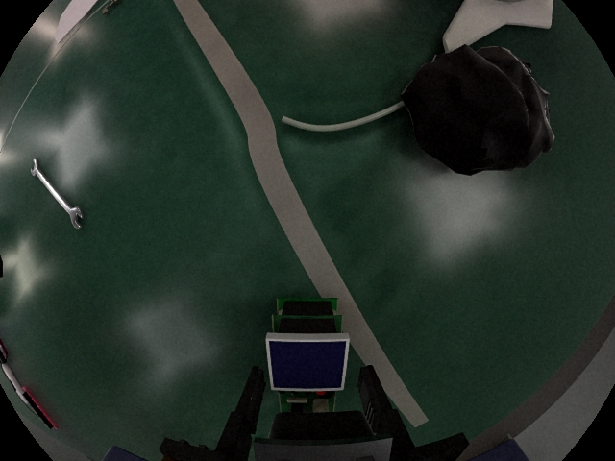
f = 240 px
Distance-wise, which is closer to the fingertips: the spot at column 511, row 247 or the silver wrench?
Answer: the spot at column 511, row 247
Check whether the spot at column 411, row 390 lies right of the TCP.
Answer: yes
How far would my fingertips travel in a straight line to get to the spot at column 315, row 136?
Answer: 132 millimeters
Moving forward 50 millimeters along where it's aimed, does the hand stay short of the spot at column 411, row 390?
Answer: no
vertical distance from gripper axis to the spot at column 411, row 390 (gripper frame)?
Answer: 45 millimeters down
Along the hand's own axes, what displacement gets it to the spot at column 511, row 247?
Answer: 143 millimeters right, 70 millimeters up and 20 millimeters forward
